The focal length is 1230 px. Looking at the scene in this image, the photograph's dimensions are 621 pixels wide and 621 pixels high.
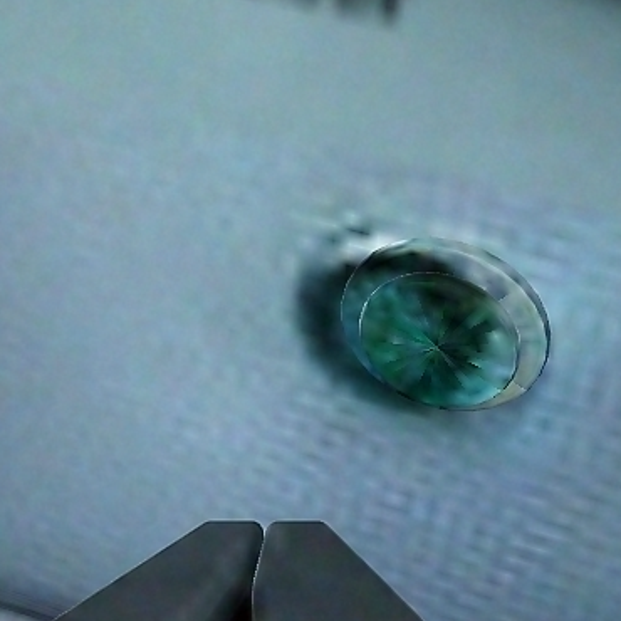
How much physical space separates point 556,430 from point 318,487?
34mm

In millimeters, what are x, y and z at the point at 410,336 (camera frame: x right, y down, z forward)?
(12, 3, 142)

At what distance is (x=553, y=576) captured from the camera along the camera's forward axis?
16.2cm

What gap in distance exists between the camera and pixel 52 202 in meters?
0.15

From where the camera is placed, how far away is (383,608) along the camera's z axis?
0.218ft

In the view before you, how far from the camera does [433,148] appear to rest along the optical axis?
0.443 ft

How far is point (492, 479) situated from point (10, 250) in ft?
0.22

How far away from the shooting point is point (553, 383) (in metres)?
0.15

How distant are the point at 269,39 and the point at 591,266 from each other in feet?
0.14

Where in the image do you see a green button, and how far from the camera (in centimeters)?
(417, 321), 14.1 centimeters

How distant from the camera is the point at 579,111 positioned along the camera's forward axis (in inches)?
5.04

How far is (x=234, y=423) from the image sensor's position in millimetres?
163

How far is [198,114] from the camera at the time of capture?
5.54 inches

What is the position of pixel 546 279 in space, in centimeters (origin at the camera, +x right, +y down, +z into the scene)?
(2.7, -0.4, 14.0)
